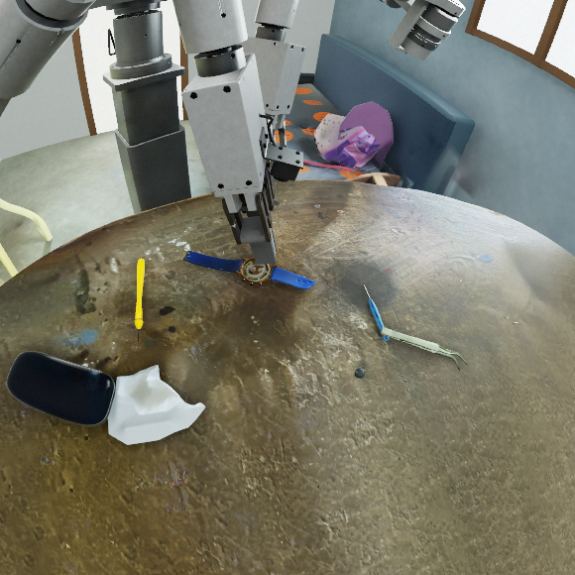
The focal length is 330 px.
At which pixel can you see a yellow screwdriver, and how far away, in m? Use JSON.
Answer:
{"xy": [142, 268], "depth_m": 0.381}

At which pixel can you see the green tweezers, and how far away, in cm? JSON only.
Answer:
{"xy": [439, 350], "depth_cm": 34.1}

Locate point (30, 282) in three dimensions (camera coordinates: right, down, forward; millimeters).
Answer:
(-357, -10, 360)

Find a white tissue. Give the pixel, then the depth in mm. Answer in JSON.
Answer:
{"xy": [142, 401], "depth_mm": 290}

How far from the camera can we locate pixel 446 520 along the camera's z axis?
23.5 centimetres

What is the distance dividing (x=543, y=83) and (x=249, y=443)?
1.509 meters

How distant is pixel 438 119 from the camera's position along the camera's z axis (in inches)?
47.76

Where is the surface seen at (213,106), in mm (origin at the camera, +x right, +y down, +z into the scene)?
(-50, -121, 195)

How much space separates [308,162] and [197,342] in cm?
153.3

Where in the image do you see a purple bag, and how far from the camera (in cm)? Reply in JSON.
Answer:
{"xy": [369, 123], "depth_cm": 152.0}

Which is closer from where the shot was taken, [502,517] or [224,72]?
[224,72]

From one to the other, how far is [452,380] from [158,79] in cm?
70.6

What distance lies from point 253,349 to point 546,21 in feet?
4.964

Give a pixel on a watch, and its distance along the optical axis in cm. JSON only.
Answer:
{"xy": [194, 256], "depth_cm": 40.8}

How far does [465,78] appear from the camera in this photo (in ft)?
4.045

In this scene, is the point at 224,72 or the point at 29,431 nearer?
the point at 224,72

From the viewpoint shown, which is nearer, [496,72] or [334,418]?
[334,418]

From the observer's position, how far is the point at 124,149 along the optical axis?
63.0 centimetres

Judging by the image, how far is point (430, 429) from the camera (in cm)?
29.6

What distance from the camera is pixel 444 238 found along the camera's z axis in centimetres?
48.9

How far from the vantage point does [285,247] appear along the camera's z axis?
0.434 metres

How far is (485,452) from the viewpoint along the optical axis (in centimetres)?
27.9

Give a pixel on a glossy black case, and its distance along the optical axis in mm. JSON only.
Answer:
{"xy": [42, 376], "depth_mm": 258}
